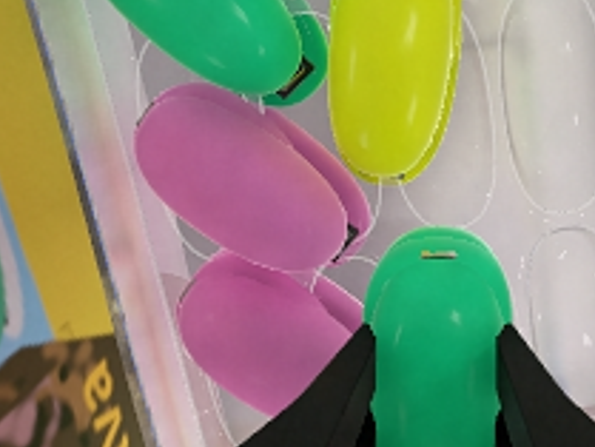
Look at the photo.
The pink oval block at column 220, row 140 is at a depth of 0.12 metres.
Of the surface at column 280, row 434 and the green oval block at column 428, row 394, the camera is closer to the surface at column 280, row 434.
The distance between the lens and the surface at column 27, row 266 is 0.12 metres.
In camera coordinates, the yellow oval block at column 391, row 32 has a depth of 0.10 metres.
In this image, the depth of the surface at column 254, row 15 is roughly 0.11 metres.
Measured from the camera, the closer of the surface at column 21, row 217 and the surface at column 431, row 317 is the surface at column 431, row 317.
Of the surface at column 9, row 160 and the surface at column 493, row 397, the one in front from the camera's view is the surface at column 493, row 397.
